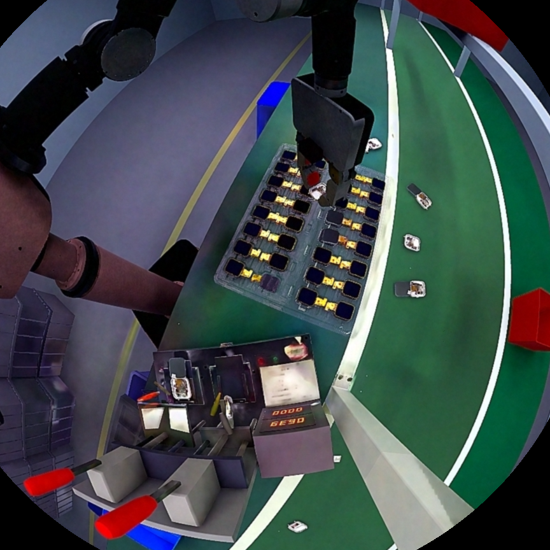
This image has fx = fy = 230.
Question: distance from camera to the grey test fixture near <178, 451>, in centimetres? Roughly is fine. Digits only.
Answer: 27

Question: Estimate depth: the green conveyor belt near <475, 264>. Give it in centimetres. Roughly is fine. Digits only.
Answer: 48

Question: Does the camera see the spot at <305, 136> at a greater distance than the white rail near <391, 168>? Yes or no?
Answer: No.

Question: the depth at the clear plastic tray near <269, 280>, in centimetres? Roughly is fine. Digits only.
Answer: 51

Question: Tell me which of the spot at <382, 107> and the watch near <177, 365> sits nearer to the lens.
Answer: watch near <177, 365>

